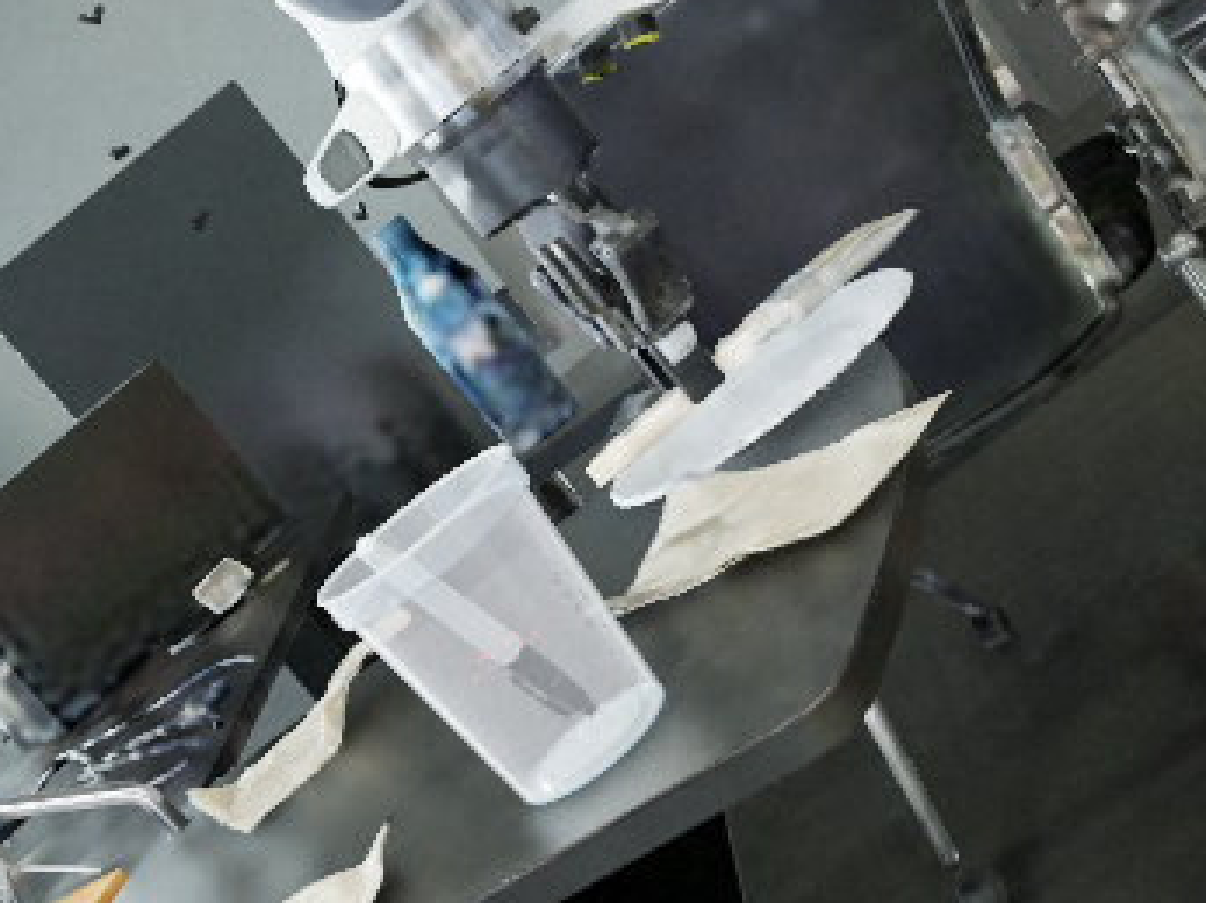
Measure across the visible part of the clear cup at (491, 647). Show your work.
Actual size ≈ 7.5 cm
Edge pixels: (425, 697), (587, 575)
Apparent size = sqrt((587 - 425)^2 + (697 - 575)^2) = 203 px
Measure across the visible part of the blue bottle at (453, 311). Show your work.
Actual size ≈ 38.5 cm
Edge pixels: (383, 224), (553, 435)
Apparent size = sqrt((553 - 383)^2 + (435 - 224)^2) = 271 px
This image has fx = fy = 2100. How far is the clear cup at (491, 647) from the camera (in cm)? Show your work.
Distance from the camera = focal length * actual size / apparent size = 2100 * 7.5 / 203 = 77.6 cm
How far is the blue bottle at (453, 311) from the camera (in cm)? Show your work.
Distance from the camera = focal length * actual size / apparent size = 2100 * 38.5 / 271 = 298.3 cm
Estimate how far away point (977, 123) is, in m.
1.864
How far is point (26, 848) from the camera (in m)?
2.444
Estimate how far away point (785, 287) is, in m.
1.065
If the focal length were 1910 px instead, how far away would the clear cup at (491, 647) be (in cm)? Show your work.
Distance from the camera = focal length * actual size / apparent size = 1910 * 7.5 / 203 = 70.6 cm
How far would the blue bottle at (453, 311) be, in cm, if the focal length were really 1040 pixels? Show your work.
Distance from the camera = focal length * actual size / apparent size = 1040 * 38.5 / 271 = 147.7 cm
